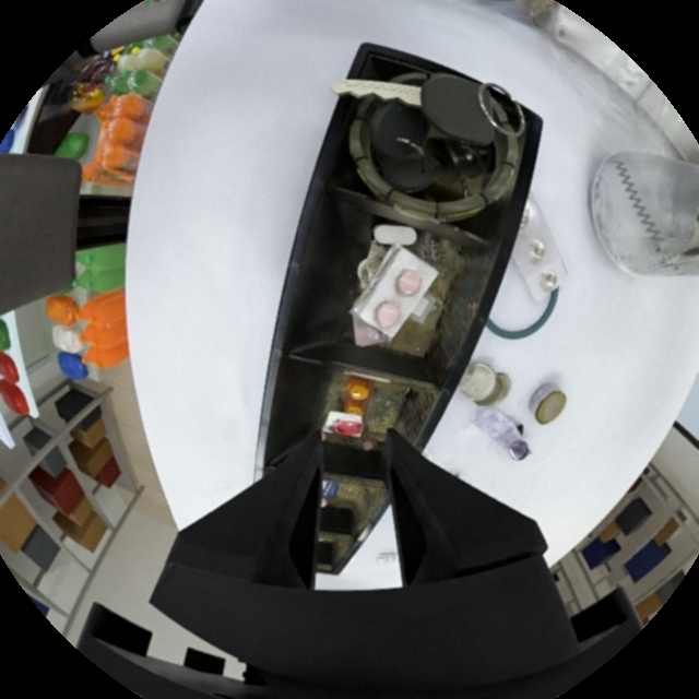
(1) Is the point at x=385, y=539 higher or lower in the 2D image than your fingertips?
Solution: lower
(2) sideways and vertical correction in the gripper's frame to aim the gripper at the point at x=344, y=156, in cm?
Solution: 0.4 centimeters to the left; 11.3 centimeters up
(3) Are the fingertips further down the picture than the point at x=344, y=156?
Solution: yes
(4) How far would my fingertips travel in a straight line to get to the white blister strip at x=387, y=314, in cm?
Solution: 5.9 centimeters
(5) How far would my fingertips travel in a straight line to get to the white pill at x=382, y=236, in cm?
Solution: 9.0 centimeters
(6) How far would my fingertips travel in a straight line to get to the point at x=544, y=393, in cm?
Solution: 13.2 centimeters
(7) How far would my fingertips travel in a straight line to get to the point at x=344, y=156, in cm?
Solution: 11.6 centimeters
